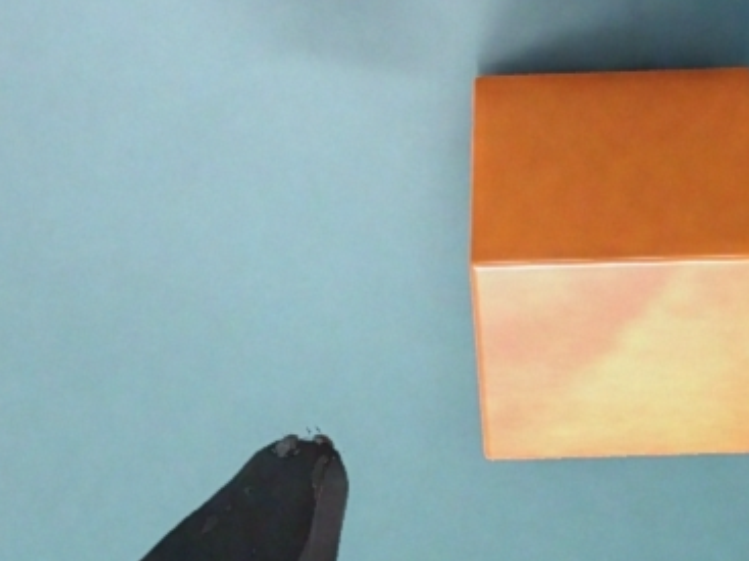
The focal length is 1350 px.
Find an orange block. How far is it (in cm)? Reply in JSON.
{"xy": [645, 351], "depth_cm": 10.9}
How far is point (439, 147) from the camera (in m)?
0.13
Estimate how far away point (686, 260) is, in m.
0.10
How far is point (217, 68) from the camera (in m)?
0.12
